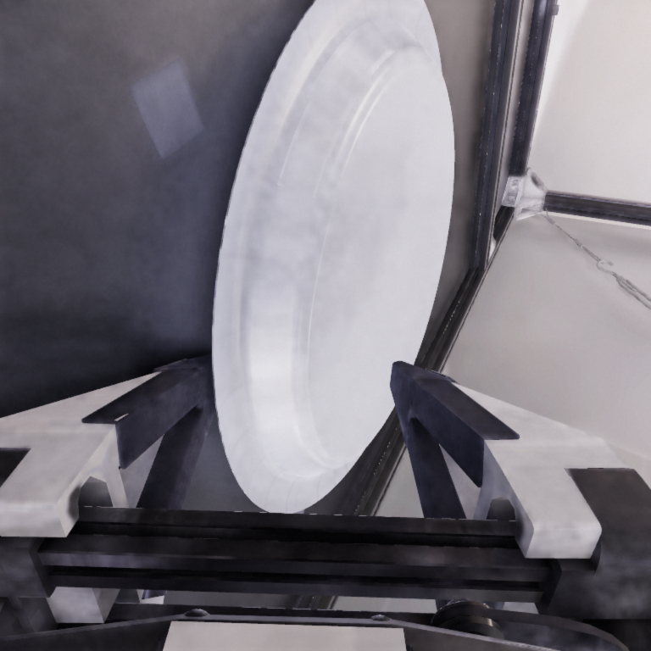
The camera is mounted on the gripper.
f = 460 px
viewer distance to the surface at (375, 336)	22.9 cm
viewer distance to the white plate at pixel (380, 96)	16.6 cm
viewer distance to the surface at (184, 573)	8.1 cm
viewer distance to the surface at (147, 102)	11.5 cm
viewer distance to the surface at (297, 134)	14.7 cm
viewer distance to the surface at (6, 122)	8.9 cm
